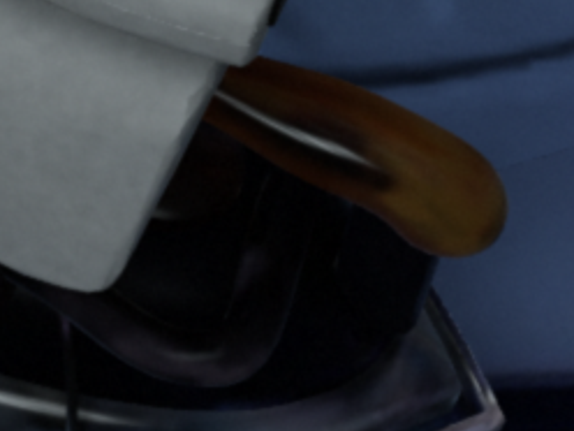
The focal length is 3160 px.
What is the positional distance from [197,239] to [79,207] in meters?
0.134

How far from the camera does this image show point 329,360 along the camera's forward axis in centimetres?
81.2

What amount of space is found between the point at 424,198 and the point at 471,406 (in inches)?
3.89

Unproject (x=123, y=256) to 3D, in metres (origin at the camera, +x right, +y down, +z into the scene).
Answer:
(-0.035, 0.009, 0.673)

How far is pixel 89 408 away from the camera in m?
0.801

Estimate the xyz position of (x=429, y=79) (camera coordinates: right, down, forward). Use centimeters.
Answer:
(4.4, -4.2, 97.2)

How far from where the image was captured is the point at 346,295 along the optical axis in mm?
808

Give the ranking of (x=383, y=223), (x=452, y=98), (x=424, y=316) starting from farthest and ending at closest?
(x=452, y=98), (x=424, y=316), (x=383, y=223)

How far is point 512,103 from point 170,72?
0.344 metres

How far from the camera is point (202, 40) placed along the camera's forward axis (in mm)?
631

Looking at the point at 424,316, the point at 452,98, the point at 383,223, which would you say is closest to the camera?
the point at 383,223

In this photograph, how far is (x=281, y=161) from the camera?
76.8 centimetres

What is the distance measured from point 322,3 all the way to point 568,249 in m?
0.111

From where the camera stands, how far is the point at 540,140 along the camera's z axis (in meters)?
0.970

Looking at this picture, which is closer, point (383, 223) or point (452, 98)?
point (383, 223)

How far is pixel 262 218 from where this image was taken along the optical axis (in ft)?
2.525

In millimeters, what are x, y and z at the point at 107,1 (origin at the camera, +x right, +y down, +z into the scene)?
(-36, -43, 629)

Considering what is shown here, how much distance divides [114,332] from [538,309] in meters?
0.210

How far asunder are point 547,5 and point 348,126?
251 mm

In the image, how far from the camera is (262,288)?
0.761 metres

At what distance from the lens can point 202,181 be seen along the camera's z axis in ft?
2.612

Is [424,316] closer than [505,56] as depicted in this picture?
Yes
